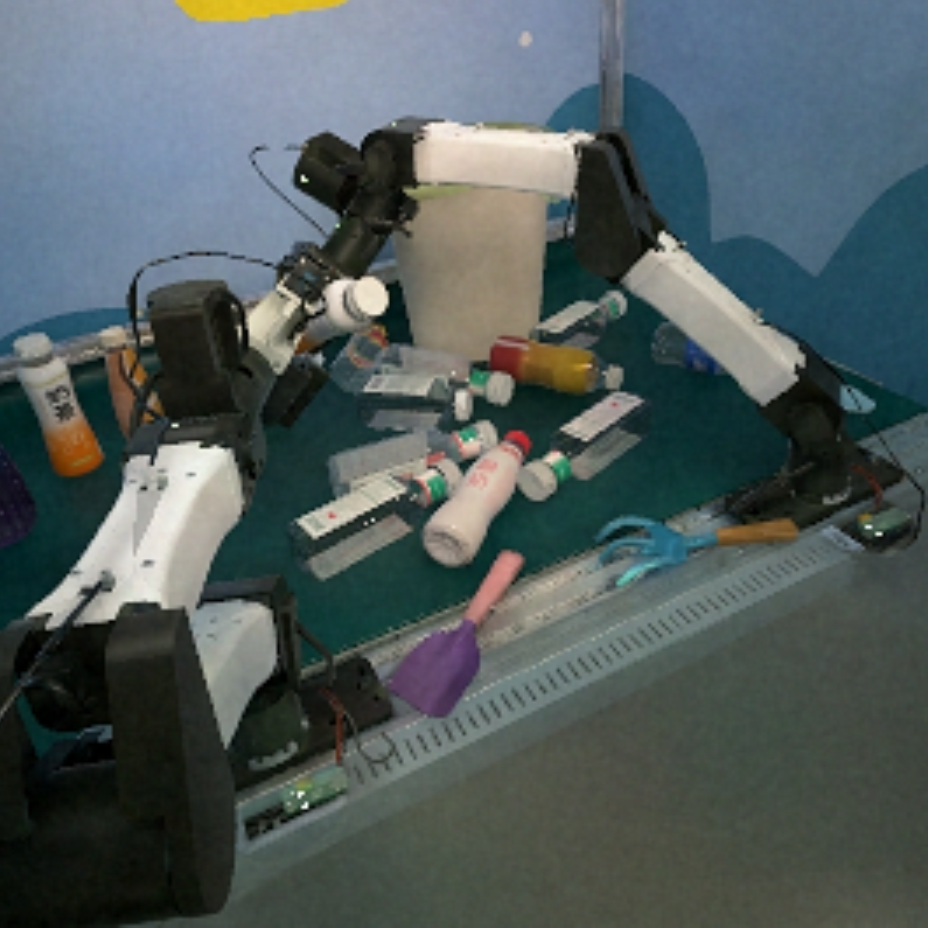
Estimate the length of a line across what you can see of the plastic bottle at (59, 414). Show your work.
True size ≈ 16.3 cm
Edges: (37, 357), (83, 475)
Size in the image = sqrt((83 - 37)^2 + (475 - 357)^2) = 127 px
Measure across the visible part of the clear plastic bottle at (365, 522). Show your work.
True size ≈ 18.7 cm
Edges: (291, 560), (447, 481)
Size in the image = sqrt((447 - 291)^2 + (560 - 481)^2) = 175 px
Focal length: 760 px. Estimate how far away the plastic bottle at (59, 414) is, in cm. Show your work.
Distance from the camera = focal length * true size / size in the image = 760 * 16.3 / 127 = 97.5 cm
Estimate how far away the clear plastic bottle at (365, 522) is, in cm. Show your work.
Distance from the camera = focal length * true size / size in the image = 760 * 18.7 / 175 = 81.2 cm
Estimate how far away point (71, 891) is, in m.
0.285
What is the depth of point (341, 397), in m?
1.094
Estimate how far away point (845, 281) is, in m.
1.076
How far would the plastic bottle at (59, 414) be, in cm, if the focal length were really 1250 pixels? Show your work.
Distance from the camera = focal length * true size / size in the image = 1250 * 16.3 / 127 = 160.4 cm
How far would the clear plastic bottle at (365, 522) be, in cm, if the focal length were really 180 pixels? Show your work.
Distance from the camera = focal length * true size / size in the image = 180 * 18.7 / 175 = 19.2 cm
